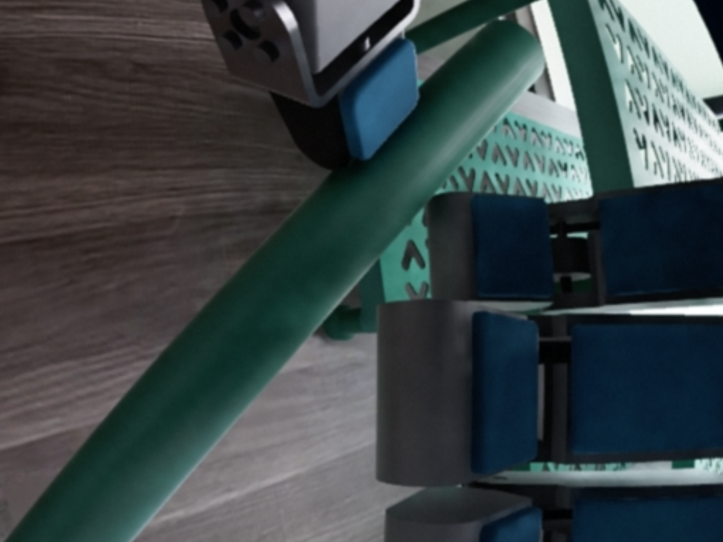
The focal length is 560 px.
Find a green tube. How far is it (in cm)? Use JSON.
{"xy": [277, 281], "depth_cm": 10.3}
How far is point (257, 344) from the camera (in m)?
0.10
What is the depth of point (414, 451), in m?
0.07
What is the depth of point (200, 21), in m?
0.37
